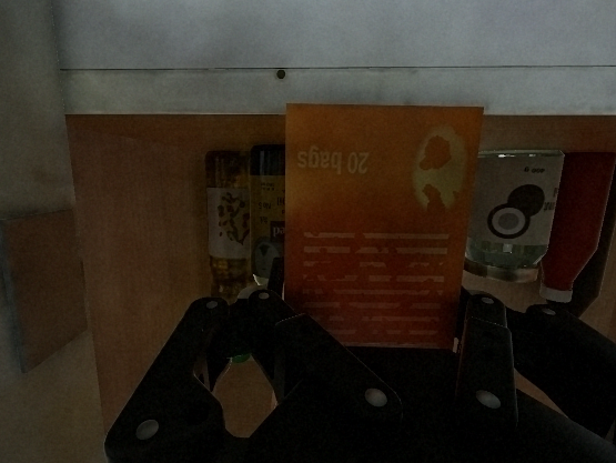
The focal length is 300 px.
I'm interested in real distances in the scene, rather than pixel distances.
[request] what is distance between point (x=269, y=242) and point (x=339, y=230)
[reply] ~6.8 in
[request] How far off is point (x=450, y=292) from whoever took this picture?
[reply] ~4.9 in
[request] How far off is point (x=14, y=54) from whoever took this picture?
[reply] ~4.1 in
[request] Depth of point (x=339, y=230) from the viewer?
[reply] ~4.5 in
